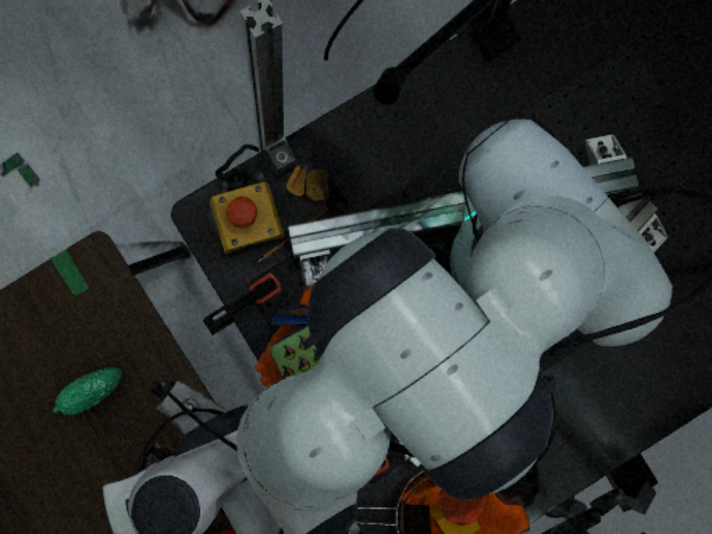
Which of the point at column 590, row 241 and the black clamp at column 213, row 320 is the camera farther from?

The black clamp at column 213, row 320.

Distance of the yellow toy at column 295, row 180 from the lens, in m? Round it.

1.5 m.

Roughly how far is the yellow box at column 246, row 228 from the yellow toy at column 295, row 180 in the actual scene, in m? Round it.

0.1 m.

How far into the scene is the point at column 659, row 142, counting from the camera, in m? Round it.

1.6 m.

Find the depth of the yellow box at column 246, row 228. In m, please. Round it.

1.5 m.

